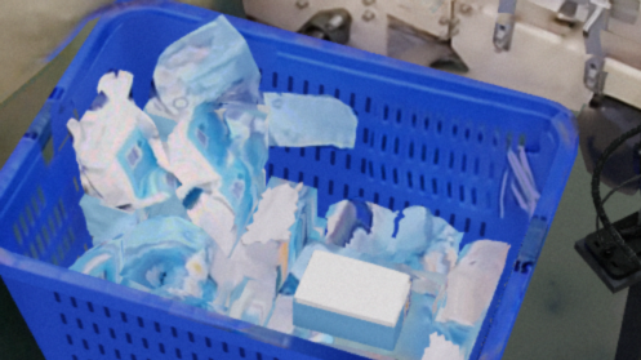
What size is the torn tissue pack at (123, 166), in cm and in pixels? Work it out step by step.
Actual span ≈ 16.0 cm
Edge pixels: (94, 100), (142, 207)
Span in the image = sqrt((142 - 94)^2 + (207 - 100)^2) = 117 px
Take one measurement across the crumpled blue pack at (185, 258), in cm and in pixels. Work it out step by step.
Actual span ≈ 13.8 cm
Edge pixels: (127, 244), (226, 268)
Span in the image = sqrt((226 - 127)^2 + (268 - 244)^2) = 102 px
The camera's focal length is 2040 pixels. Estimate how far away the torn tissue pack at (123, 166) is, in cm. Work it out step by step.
Distance = focal length * actual span / span in the image = 2040 * 16.0 / 117 = 279.0 cm
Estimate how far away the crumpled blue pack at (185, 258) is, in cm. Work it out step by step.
Distance = focal length * actual span / span in the image = 2040 * 13.8 / 102 = 276.0 cm
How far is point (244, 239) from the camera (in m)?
2.836
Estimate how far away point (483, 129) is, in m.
2.796
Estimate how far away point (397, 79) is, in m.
2.783
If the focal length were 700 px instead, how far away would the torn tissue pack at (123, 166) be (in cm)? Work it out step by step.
Distance = focal length * actual span / span in the image = 700 * 16.0 / 117 = 95.7 cm
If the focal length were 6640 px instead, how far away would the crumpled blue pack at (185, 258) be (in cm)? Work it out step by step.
Distance = focal length * actual span / span in the image = 6640 * 13.8 / 102 = 898.4 cm
